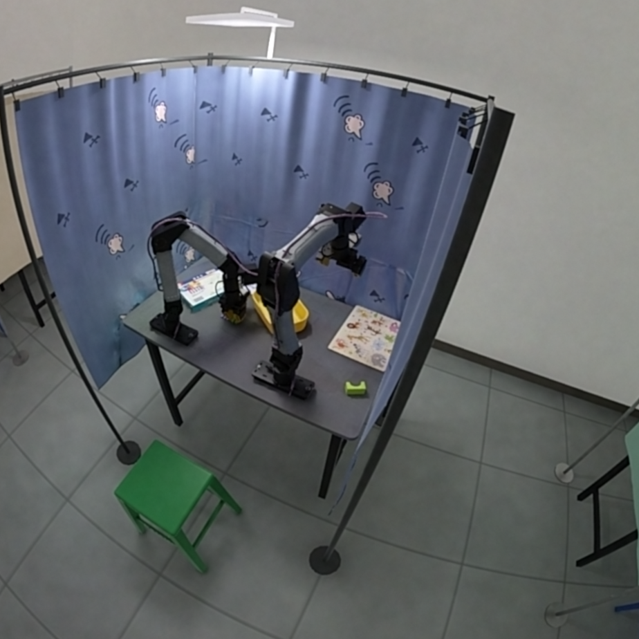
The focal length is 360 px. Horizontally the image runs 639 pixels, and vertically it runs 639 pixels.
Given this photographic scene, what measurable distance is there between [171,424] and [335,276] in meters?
1.171

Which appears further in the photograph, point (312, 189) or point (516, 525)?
point (516, 525)

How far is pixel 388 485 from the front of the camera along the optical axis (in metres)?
1.644

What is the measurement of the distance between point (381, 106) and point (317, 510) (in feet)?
5.423

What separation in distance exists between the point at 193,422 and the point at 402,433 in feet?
3.691

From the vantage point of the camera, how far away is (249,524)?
4.729ft

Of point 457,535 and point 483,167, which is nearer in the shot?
point 483,167

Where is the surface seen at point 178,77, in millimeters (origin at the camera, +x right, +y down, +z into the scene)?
(-537, -856, 1044)

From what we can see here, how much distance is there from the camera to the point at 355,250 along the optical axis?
1060 mm

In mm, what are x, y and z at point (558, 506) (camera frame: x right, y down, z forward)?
(1284, 1067, 1515)

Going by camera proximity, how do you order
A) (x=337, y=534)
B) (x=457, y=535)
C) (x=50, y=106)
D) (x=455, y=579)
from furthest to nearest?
1. (x=457, y=535)
2. (x=455, y=579)
3. (x=337, y=534)
4. (x=50, y=106)

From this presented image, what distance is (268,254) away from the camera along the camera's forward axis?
829 millimetres

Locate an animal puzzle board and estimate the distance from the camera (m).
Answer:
(389, 347), 1.318 m

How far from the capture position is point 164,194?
1.274 m

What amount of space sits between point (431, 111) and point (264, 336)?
95.5cm

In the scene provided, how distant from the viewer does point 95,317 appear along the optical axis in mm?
1153

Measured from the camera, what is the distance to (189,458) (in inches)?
65.03

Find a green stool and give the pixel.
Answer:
[144, 492]

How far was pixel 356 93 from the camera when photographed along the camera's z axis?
1.020 meters
